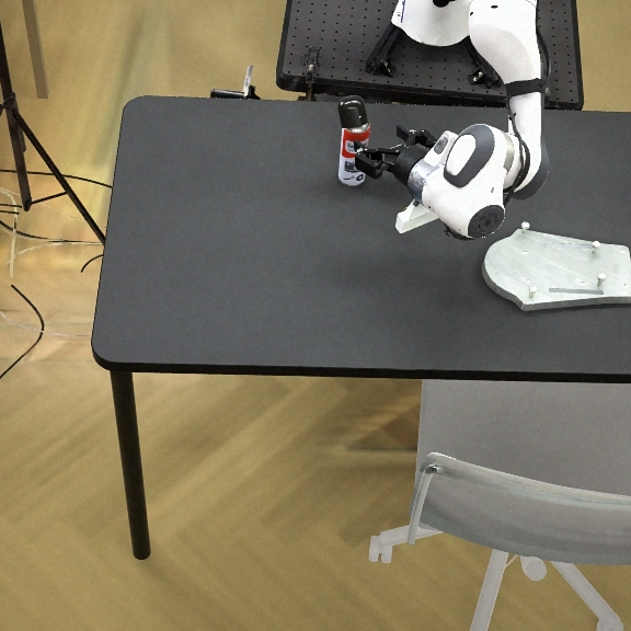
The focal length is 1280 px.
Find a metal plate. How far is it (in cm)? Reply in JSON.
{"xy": [554, 275], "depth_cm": 236.6}
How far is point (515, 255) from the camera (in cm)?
239.2
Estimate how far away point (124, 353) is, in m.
2.23
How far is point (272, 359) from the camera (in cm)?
223.4
